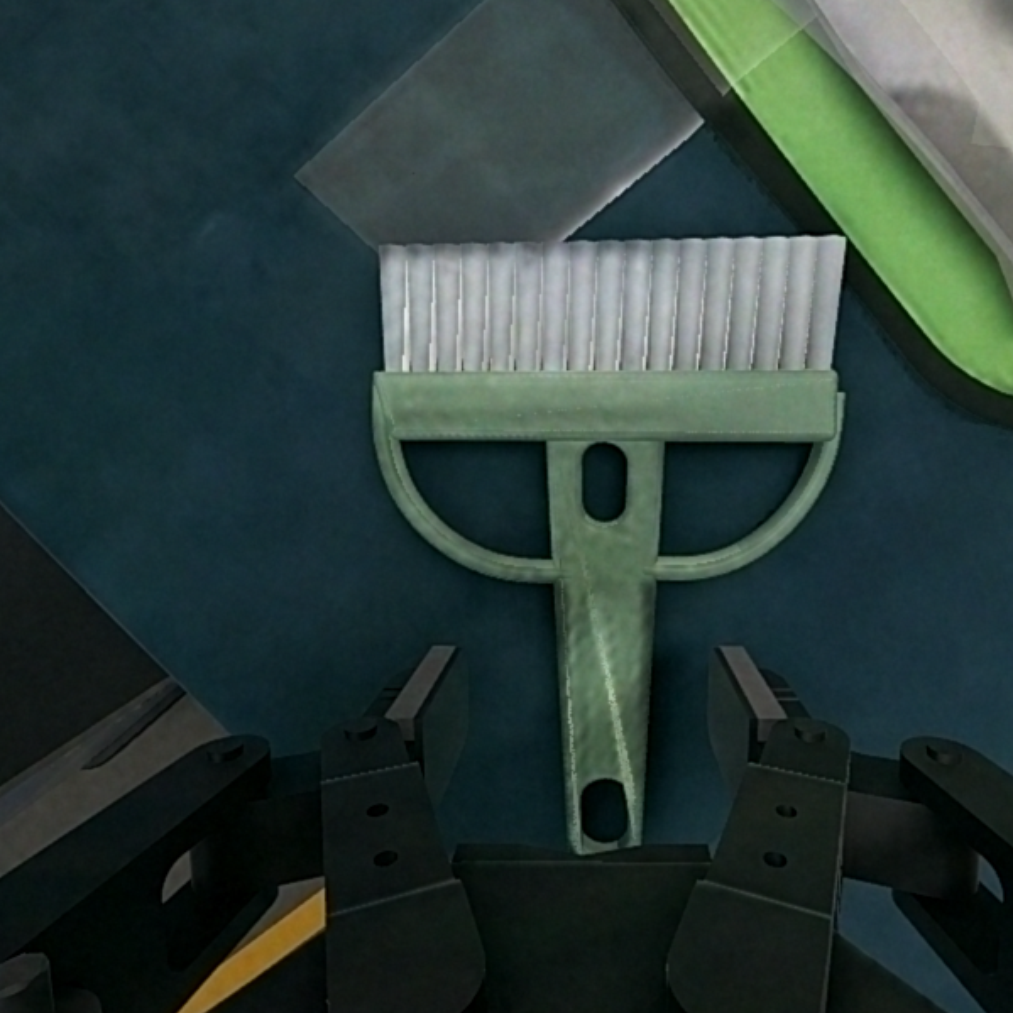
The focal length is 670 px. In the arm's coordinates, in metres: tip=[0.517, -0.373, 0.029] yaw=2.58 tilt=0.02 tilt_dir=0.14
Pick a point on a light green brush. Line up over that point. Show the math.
Light green brush: pixel (731, 303)
Where the gripper would land: (589, 666)
Offset right in the picture ≈ 0.031 m
Offset up in the picture ≈ 0.086 m
Picture right, in the arm's axes = (cos(yaw), sin(yaw)) = (cos(2.58), sin(2.58)) = (-0.846, 0.533)
Picture up, in the arm's axes = (-sin(yaw), cos(yaw)) = (-0.533, -0.846)
Move = offset right * picture right + offset up * picture up = 0.031 * (-0.846, 0.533) + 0.086 * (-0.533, -0.846) = (-0.072, -0.056) m
Goal = tip + move = (0.517, -0.373) + (-0.072, -0.056) = (0.445, -0.429) m
Distance to move = sqrt((-0.072)^2 + (-0.056)^2) = 0.091 m
Lined up already (within 0.02 m)? 0.091 >= 0.02, so no
